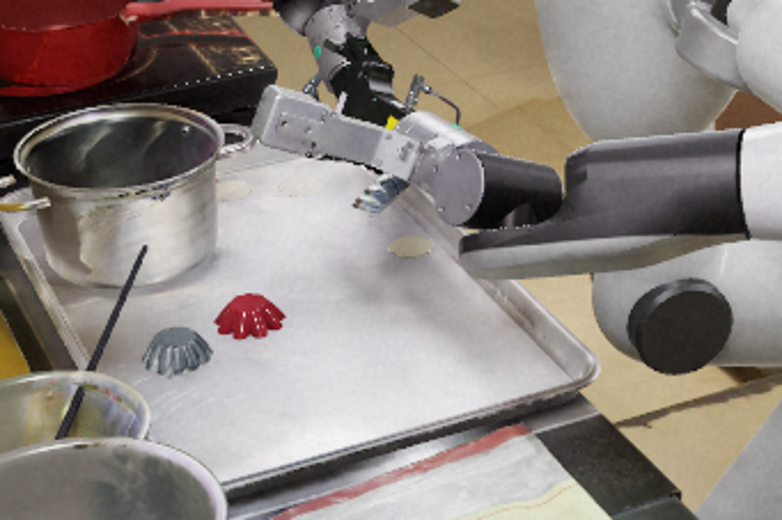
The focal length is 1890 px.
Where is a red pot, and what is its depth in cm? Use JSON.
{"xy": [79, 17], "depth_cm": 226.2}
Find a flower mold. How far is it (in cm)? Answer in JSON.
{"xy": [241, 312], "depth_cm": 175.0}
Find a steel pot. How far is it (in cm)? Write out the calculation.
Location: (166, 156)
Opposite edges: (16, 148), (217, 227)
Span in pixels = sqrt((217 - 16)^2 + (227 - 148)^2) = 216 px
True span: about 20.8 cm
Distance = focal length * true span / span in pixels = 1890 * 20.8 / 216 = 182.0 cm
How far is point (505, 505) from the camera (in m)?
1.503
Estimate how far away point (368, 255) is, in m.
1.891
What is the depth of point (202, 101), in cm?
215.8
